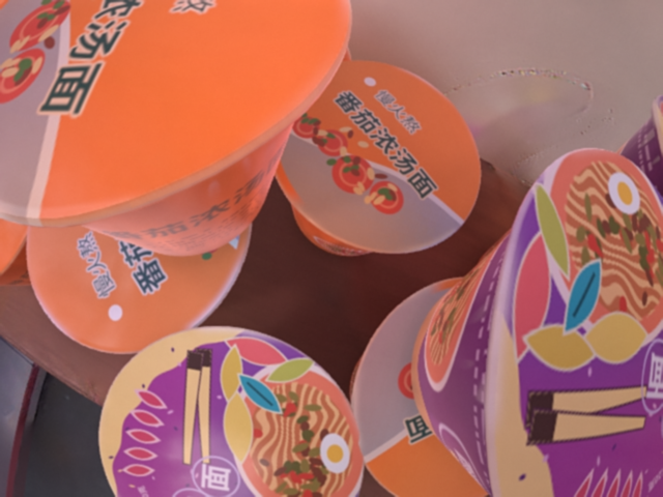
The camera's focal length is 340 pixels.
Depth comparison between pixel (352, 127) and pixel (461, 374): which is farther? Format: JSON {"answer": "pixel (352, 127)"}
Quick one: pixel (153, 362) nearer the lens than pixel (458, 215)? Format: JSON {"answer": true}
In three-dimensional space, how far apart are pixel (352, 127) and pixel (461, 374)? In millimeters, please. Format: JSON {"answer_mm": 152}
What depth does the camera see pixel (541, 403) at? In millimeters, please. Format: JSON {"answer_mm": 60}
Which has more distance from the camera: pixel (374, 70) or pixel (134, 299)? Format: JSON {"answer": "pixel (374, 70)"}
